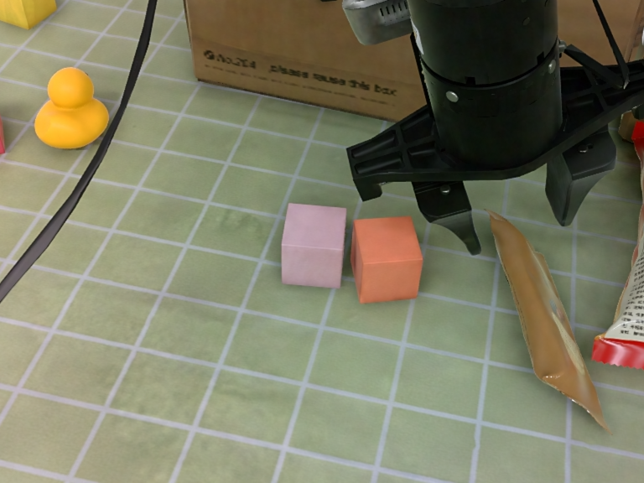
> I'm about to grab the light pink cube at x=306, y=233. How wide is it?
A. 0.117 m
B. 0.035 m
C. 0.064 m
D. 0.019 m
B. 0.035 m
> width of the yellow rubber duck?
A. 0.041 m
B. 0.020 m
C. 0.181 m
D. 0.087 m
A. 0.041 m
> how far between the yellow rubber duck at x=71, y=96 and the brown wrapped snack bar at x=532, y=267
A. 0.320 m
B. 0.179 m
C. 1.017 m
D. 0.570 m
A. 0.320 m
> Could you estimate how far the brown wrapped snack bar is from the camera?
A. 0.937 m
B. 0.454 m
B. 0.454 m
